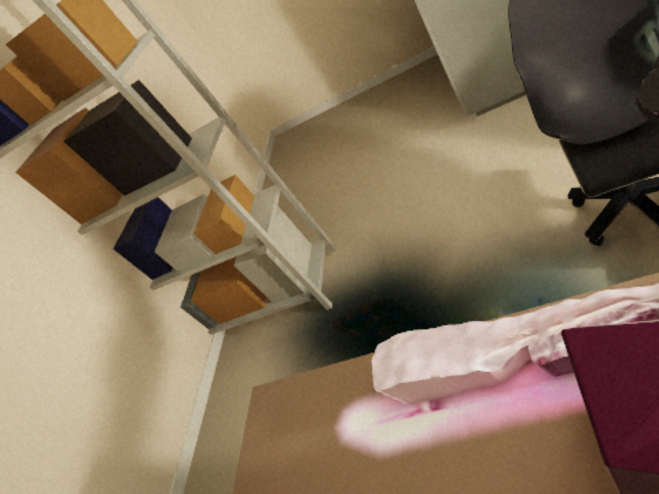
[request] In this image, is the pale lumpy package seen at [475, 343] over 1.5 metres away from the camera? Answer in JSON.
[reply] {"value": false}
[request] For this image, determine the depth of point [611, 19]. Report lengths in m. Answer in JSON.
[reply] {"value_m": 1.52}
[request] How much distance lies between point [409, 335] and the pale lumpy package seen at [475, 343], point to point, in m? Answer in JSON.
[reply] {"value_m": 0.14}
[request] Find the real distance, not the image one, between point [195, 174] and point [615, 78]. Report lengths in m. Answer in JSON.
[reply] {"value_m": 1.55}
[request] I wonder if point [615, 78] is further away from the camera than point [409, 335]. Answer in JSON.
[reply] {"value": true}
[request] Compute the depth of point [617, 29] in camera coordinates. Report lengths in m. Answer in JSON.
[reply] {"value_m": 1.53}
